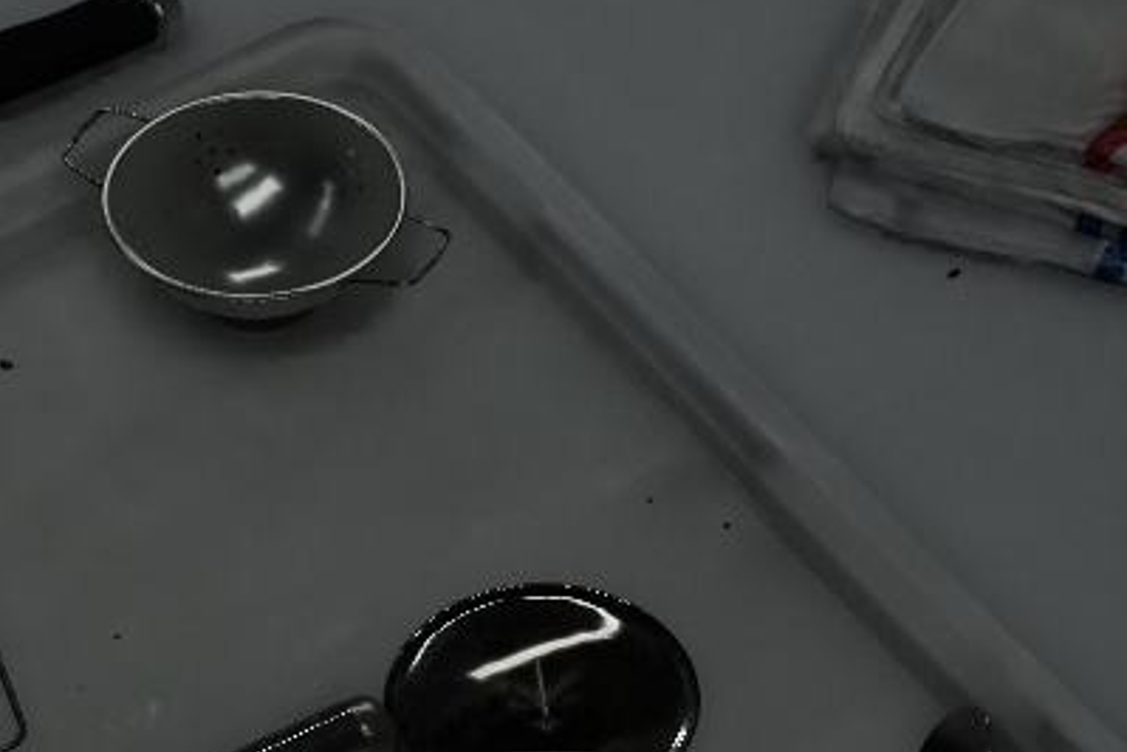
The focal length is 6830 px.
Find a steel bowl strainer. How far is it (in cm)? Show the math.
Position in the image: (278, 253)
Opposite edges: (107, 229), (409, 192)
Size in the image = √((409 − 107)² + (229 − 192)²) = 304 px
True size ≈ 9.6 cm
Distance = focal length × true size ÷ size in the image = 6830 × 9.6 ÷ 304 = 215.7 cm
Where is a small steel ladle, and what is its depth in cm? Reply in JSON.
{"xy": [964, 730], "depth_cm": 203.1}
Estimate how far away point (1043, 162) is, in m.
2.16
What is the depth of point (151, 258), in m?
2.18
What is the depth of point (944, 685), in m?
2.05
